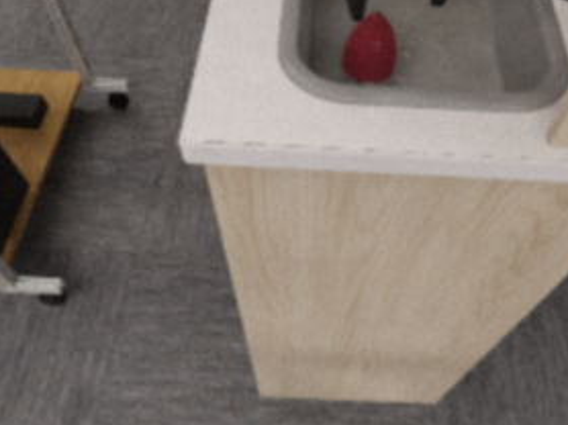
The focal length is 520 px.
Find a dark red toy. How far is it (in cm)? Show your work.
Position in the image: (366, 48)
Edge pixels: (368, 16), (368, 83)
Size in the image = 83 - 16 = 67 px
Actual size: about 4.8 cm
Distance = focal length * actual size / size in the image = 520 * 4.8 / 67 = 37.3 cm
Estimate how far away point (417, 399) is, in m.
0.801
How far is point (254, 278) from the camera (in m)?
0.446
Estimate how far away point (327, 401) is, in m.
0.817
